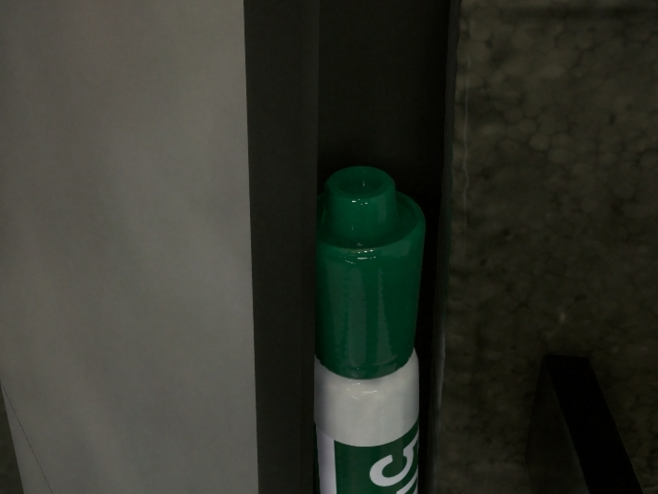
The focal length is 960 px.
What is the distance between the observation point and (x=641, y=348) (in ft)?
0.463

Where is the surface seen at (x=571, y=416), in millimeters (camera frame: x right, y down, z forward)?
(33, 23, 132)

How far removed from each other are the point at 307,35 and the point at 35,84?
1.694ft

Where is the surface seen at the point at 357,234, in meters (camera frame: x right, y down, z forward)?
(0.004, -0.002, 0.131)

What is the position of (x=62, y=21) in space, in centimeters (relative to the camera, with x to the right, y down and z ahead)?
(-13.9, -11.7, 49.9)

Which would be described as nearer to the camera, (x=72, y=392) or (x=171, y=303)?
(x=171, y=303)

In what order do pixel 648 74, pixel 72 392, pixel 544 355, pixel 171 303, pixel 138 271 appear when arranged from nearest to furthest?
pixel 648 74 < pixel 544 355 < pixel 171 303 < pixel 138 271 < pixel 72 392

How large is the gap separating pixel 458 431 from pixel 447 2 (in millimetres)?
66

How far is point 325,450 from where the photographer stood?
154mm

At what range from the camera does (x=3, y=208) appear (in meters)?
0.826

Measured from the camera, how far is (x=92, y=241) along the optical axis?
1.877 ft

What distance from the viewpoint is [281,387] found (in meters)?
0.148

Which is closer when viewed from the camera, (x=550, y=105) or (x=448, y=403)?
(x=550, y=105)

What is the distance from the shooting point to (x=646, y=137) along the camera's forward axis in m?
0.123

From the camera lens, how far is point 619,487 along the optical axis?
122 mm

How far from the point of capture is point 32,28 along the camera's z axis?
21.99 inches

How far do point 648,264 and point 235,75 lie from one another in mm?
217

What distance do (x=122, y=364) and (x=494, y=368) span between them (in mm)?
473

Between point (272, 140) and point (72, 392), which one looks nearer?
point (272, 140)

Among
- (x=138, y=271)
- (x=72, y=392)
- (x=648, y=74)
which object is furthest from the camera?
(x=72, y=392)

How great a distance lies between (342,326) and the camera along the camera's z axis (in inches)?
5.38

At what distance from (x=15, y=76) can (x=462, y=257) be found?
563 millimetres

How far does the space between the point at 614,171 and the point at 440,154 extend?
0.108 ft
